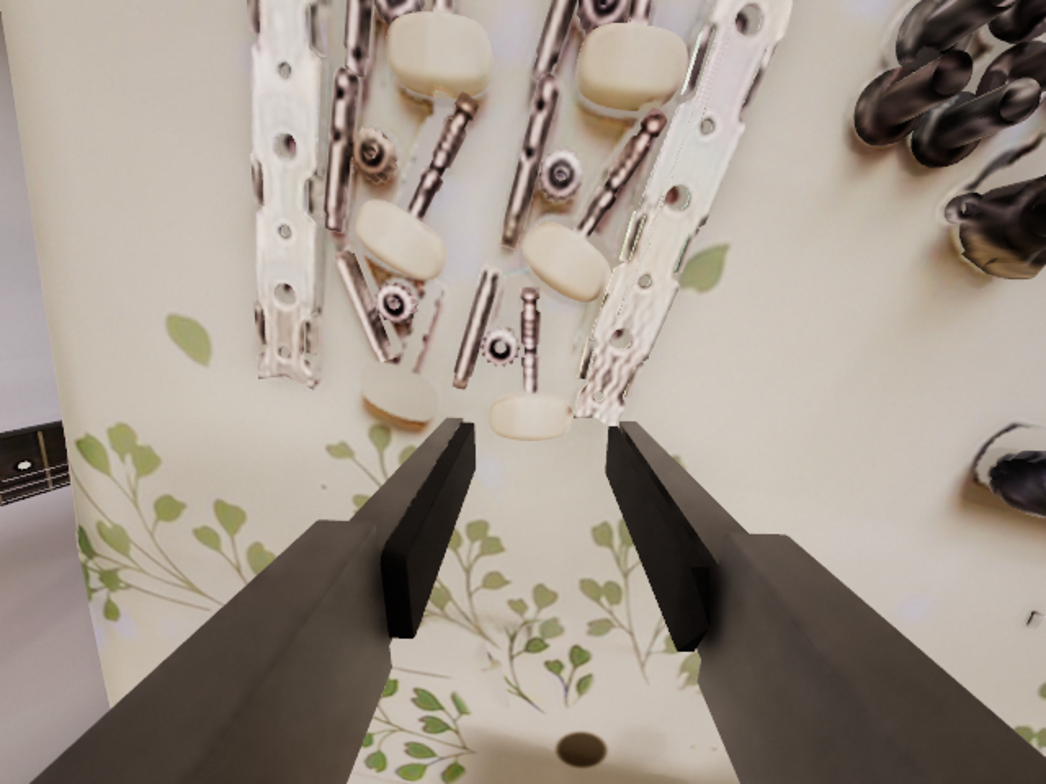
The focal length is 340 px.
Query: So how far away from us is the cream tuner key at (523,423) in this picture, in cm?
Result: 9.4 cm
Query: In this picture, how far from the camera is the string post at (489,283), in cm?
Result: 8.7 cm
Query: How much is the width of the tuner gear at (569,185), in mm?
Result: 11 mm
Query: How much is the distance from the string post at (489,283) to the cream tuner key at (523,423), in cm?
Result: 3.8 cm
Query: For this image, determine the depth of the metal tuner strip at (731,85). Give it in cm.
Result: 7.5 cm
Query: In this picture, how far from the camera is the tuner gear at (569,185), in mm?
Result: 81 mm
